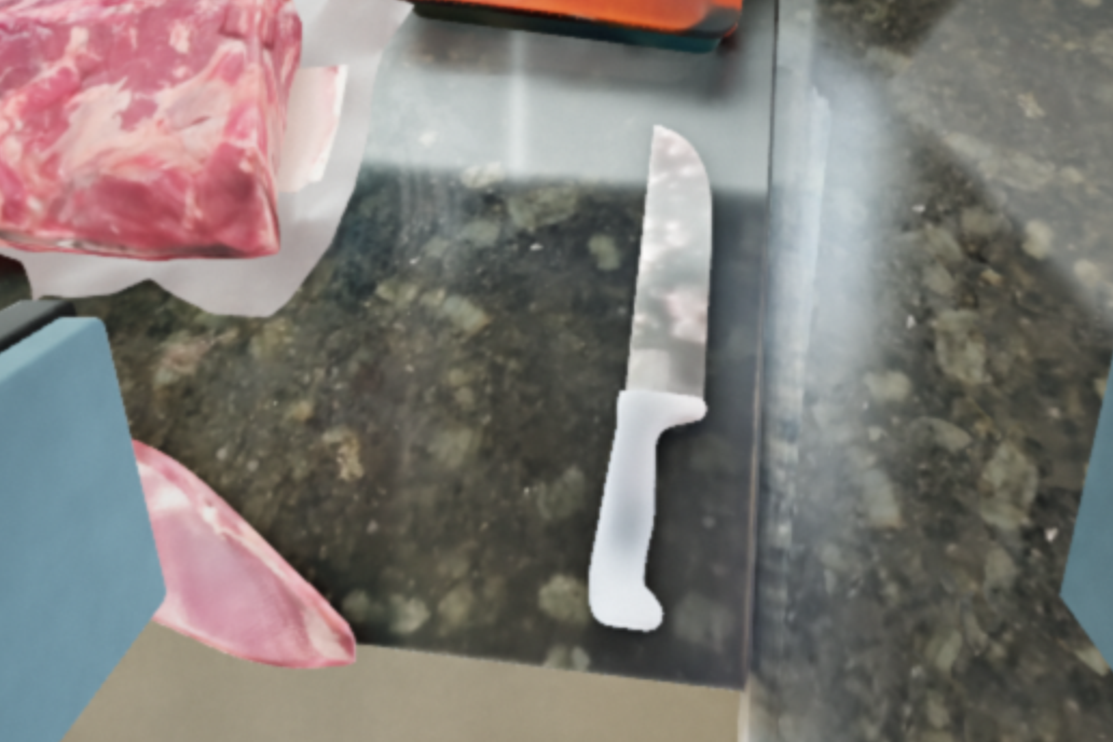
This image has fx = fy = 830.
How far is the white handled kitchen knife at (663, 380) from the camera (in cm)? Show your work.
Actual span: about 4.6 cm
Opposite edges: (627, 375), (703, 386)
Apparent span = sqrt((703 - 627)^2 + (386 - 375)^2) = 77 px
Distance from the camera = focal length * actual span / apparent span = 830 * 4.6 / 77 = 49.6 cm
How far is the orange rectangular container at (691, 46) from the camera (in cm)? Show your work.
Actual span: about 23.4 cm
Opposite edges: (412, 10), (715, 47)
Apparent span = sqrt((715 - 412)^2 + (47 - 10)^2) = 305 px
Distance from the camera = focal length * actual span / apparent span = 830 * 23.4 / 305 = 63.7 cm
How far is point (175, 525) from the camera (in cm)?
47.1
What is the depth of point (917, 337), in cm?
50.7
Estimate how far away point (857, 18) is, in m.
0.622
